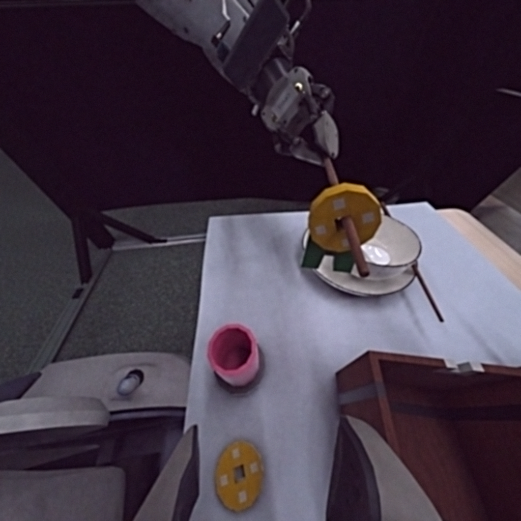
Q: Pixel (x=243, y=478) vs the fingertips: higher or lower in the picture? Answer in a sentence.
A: Pixel (x=243, y=478) is lower in the picture.
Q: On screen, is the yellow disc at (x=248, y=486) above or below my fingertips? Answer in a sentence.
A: The yellow disc at (x=248, y=486) appears below the fingertips in the picture.
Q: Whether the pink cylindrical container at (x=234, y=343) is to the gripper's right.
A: No.
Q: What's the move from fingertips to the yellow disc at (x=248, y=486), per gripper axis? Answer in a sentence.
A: The TCP reaches the yellow disc at (x=248, y=486) after a tool-frame translation of 1.3 centimetres left, 12.8 centimetres down and 4.4 centimetres forward.
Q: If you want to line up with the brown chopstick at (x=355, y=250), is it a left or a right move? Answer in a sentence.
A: The brown chopstick at (x=355, y=250) is positioned to the gripper's right.
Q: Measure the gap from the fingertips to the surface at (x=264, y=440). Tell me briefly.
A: The surface at (x=264, y=440) lies roughly 14.2 centimetres from the fingertips.
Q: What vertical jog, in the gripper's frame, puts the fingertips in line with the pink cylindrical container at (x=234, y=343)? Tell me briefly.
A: Move the gripper 4.6 centimetres down.
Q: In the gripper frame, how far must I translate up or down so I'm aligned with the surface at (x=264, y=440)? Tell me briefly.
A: It's 12.0 centimetres down.
